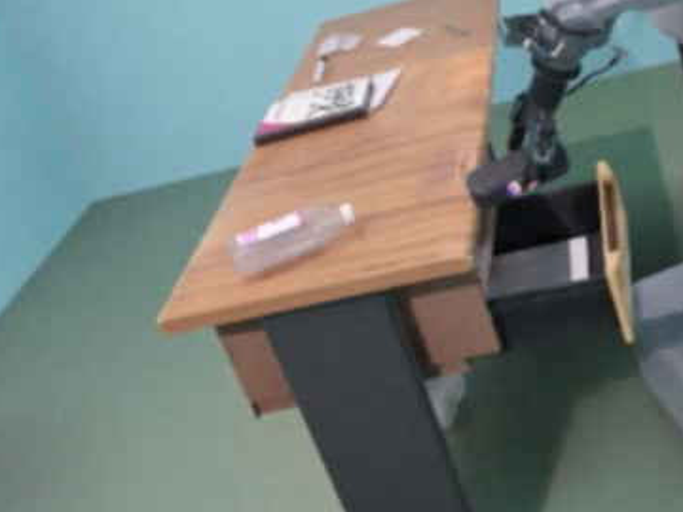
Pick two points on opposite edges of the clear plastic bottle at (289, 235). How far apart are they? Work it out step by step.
Actual span ≈ 17.8 cm
Opposite edges: (231, 259), (343, 215)
Span in the image = √((343 - 231)² + (259 - 215)²) = 120 px
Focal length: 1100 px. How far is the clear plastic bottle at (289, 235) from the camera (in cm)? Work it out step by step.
Depth = focal length × actual span / span in the image = 1100 × 17.8 / 120 = 163.2 cm
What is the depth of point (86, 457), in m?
2.710
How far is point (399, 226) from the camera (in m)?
1.662
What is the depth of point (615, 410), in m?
2.268
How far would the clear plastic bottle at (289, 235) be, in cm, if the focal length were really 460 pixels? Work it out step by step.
Depth = focal length × actual span / span in the image = 460 × 17.8 / 120 = 68.2 cm
